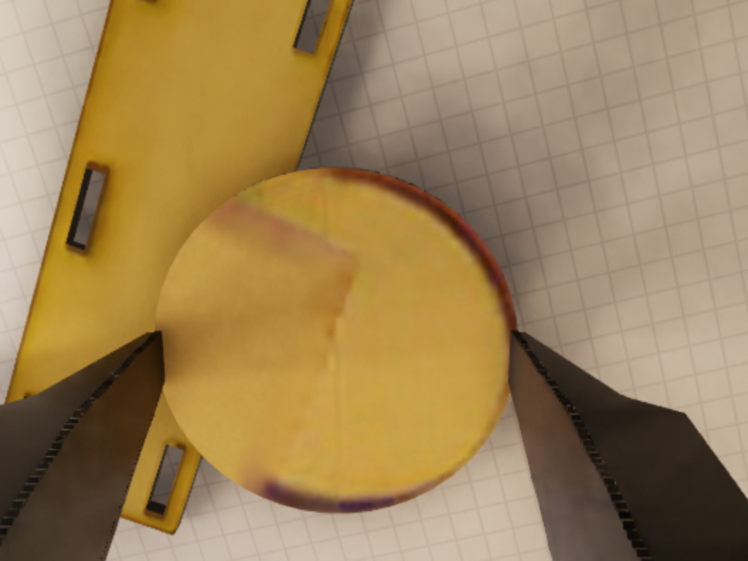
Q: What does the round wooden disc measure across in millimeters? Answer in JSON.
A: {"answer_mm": 55}
